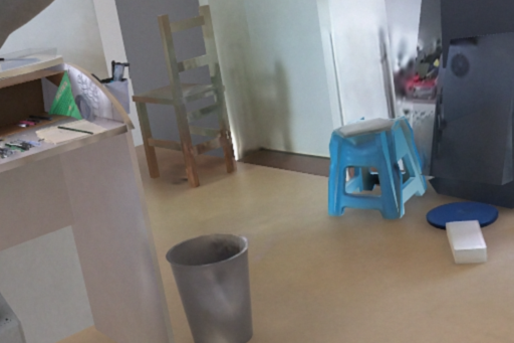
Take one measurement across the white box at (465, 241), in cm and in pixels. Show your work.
Physical size ≈ 10.6 cm
Edge pixels: (449, 244), (483, 239)
Size in the image = √((483 - 449)² + (244 - 239)²) = 34 px
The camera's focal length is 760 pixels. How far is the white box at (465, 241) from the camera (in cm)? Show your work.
Distance = focal length × physical size / size in the image = 760 × 10.6 / 34 = 236.9 cm
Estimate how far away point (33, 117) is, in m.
2.16
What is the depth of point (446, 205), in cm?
289.1
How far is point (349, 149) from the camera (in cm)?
298.4
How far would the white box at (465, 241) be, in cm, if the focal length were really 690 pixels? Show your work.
Distance = focal length × physical size / size in the image = 690 × 10.6 / 34 = 215.1 cm
